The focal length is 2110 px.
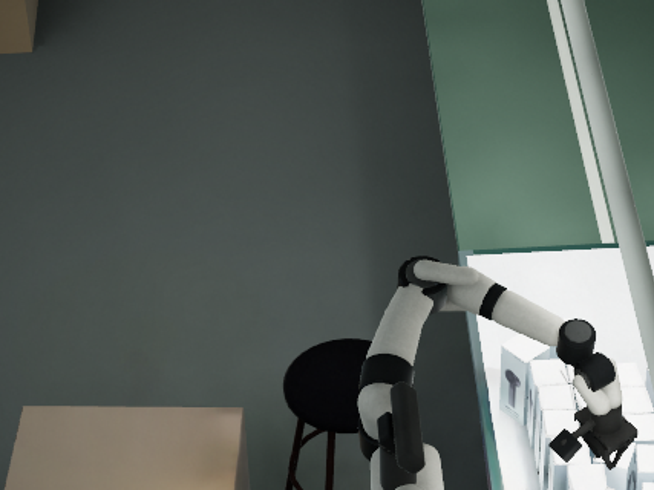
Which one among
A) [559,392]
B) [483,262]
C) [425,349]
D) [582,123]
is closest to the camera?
[559,392]

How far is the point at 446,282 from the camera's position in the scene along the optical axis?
11.899 ft

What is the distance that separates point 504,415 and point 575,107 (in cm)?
110.6

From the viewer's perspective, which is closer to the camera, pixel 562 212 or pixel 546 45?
pixel 562 212

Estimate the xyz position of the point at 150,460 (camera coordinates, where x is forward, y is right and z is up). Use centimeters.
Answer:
(477.8, -39.8, -48.6)

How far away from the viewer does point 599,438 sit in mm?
3602

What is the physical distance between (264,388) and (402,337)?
6.669 ft

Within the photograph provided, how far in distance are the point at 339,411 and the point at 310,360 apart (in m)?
0.185

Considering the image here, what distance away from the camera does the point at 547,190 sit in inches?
195.17

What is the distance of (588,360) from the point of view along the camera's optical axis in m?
3.568

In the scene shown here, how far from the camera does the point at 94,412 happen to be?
4.904m

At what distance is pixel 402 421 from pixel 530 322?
0.364 m

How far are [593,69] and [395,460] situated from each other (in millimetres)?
886

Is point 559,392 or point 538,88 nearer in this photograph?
point 559,392

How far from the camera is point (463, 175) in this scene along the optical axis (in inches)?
197.37

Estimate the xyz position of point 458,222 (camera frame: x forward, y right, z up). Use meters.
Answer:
(4.875, 0.304, 0.051)

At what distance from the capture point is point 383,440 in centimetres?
334.9

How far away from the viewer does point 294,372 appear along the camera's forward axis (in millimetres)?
4917

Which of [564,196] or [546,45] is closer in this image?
[564,196]

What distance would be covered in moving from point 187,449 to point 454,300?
1.323 meters

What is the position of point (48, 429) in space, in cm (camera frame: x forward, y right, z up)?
(486.5, -64.1, -42.5)

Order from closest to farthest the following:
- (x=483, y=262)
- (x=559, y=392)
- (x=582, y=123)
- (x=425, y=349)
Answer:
(x=559, y=392) → (x=483, y=262) → (x=582, y=123) → (x=425, y=349)

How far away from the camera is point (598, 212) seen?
16.027 feet
